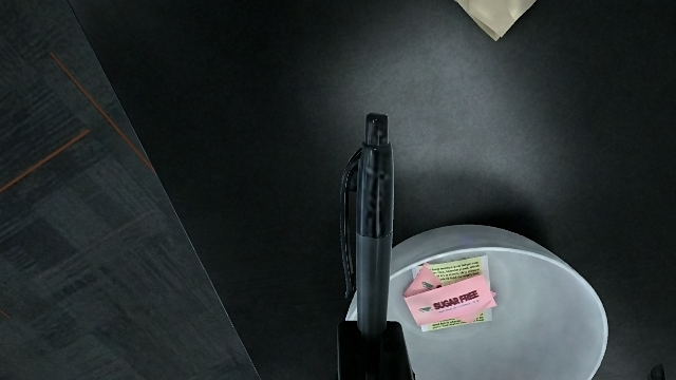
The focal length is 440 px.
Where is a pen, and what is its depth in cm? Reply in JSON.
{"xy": [368, 165], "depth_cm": 11.3}
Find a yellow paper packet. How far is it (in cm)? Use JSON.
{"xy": [454, 276], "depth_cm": 32.4}
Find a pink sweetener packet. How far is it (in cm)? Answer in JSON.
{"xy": [431, 282], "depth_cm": 32.6}
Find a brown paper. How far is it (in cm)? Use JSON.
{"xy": [496, 16], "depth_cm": 24.5}
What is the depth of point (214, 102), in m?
0.275
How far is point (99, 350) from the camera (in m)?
1.763
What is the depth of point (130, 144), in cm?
134.2
